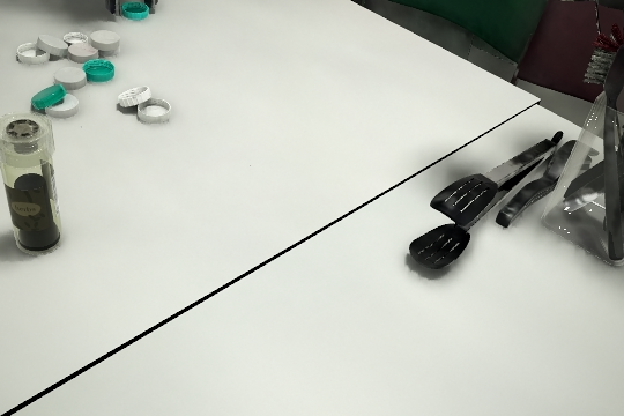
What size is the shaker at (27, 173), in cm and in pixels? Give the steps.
Actual span: about 13.6 cm
Opposite edges: (19, 111), (39, 254)
Span in the image = sqrt((39 - 19)^2 + (254 - 111)^2) = 144 px
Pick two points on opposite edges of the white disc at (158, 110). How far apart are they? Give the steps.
Actual span: about 4.0 cm
Opposite edges: (137, 110), (171, 110)
Span in the image = 171 - 137 = 34 px
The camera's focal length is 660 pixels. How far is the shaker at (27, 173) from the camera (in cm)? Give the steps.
Depth = focal length * actual span / span in the image = 660 * 13.6 / 144 = 62.3 cm
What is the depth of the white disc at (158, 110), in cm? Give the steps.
Depth = focal length * actual span / span in the image = 660 * 4.0 / 34 = 77.6 cm
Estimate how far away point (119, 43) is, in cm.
91.0
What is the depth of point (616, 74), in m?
0.629
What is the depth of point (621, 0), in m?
0.670
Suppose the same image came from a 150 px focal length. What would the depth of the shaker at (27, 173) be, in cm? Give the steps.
Depth = focal length * actual span / span in the image = 150 * 13.6 / 144 = 14.2 cm
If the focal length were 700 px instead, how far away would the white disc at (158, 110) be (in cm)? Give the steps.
Depth = focal length * actual span / span in the image = 700 * 4.0 / 34 = 82.4 cm
